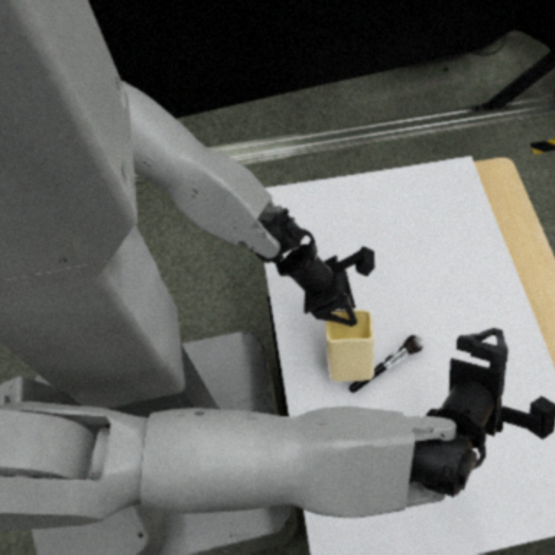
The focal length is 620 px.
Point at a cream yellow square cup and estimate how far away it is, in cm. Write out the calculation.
Position in the image: (341, 354)
Endpoints: (326, 345), (374, 345)
Apparent span = 374 − 326 = 48 px
Physical span ≈ 8.1 cm
Depth = focal length × physical span ÷ apparent span = 620 × 8.1 ÷ 48 = 104.6 cm
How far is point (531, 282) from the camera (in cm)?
127.4
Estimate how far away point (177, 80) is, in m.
2.12
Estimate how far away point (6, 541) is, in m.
1.57
